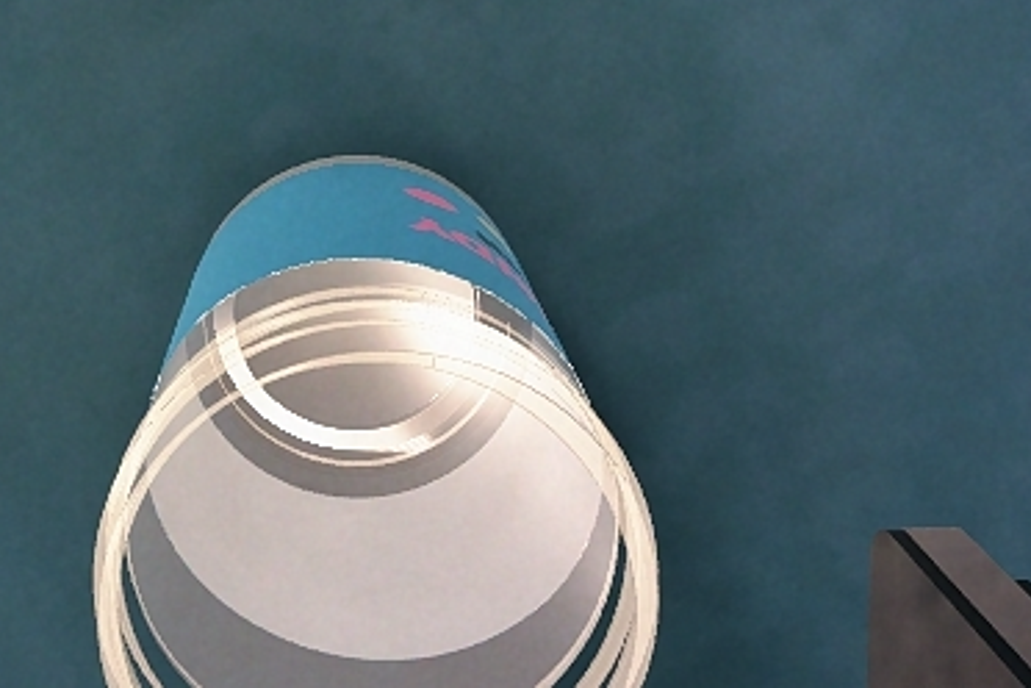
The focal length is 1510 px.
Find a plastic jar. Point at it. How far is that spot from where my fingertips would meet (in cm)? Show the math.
Where the fingertips would meet: pixel (409, 610), depth ≈ 14.7 cm
Plastic jar: pixel (483, 495), depth ≈ 16.0 cm
Forward = object depth - fingertip depth = 16.0 - 14.7 = 1.3 cm
Right of the fingertips ≈ 0.9 cm
Down from the fingertips ≈ -0.9 cm
Distance = √(forward² + right² + down²) = √(1.3² + 0.9² + (-0.9)²) = 1.8 cm
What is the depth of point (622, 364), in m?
0.251
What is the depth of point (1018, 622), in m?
0.116
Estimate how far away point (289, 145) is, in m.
0.244
